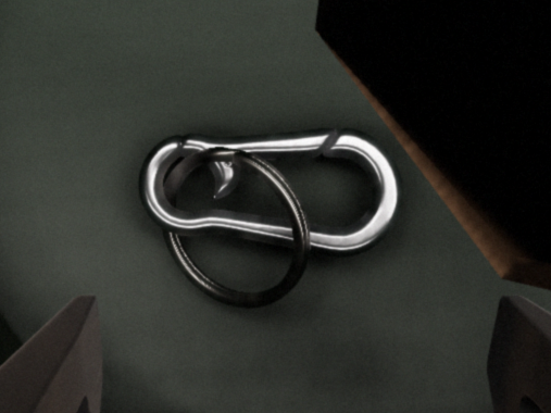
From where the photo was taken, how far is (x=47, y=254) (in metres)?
0.181

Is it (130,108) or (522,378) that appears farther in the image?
(130,108)

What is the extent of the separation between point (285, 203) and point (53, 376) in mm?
67

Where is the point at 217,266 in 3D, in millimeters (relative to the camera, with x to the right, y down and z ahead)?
(-11, 12, 180)

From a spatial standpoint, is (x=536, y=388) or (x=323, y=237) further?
(x=323, y=237)

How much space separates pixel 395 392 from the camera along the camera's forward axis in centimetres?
18.2

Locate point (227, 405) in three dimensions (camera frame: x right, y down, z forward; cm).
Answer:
(-0.9, 3.9, 18.3)

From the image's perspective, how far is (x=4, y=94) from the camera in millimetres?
178

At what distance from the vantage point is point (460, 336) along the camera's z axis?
0.592 ft

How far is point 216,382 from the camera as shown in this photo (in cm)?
18.3

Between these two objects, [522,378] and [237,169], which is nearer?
[522,378]

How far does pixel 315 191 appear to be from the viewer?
0.585ft

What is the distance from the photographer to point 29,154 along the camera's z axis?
17.9 centimetres

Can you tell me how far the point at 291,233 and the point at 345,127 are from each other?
0.023 meters

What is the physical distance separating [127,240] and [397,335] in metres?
0.054

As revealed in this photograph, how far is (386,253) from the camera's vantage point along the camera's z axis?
17.9 cm

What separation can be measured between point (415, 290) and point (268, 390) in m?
0.034
